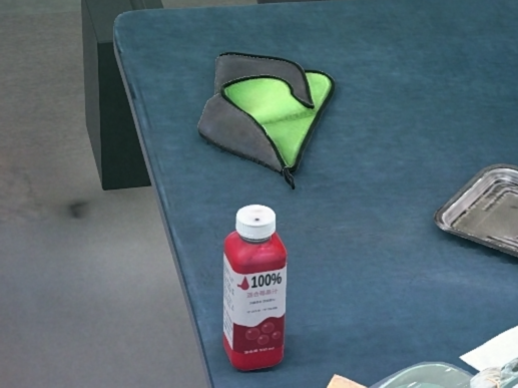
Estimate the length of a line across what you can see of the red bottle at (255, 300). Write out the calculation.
Physical span ~ 7.0 cm
Endpoints: (223, 300), (285, 300)
Apparent span = 285 - 223 = 62 px
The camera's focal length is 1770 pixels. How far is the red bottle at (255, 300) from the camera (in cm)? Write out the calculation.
Depth = focal length * physical span / apparent span = 1770 * 7.0 / 62 = 199.8 cm
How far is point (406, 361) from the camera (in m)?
1.952
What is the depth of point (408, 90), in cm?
248.5
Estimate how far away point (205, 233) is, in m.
2.157
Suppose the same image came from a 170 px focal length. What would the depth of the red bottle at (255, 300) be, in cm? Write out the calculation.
Depth = focal length * physical span / apparent span = 170 * 7.0 / 62 = 19.2 cm
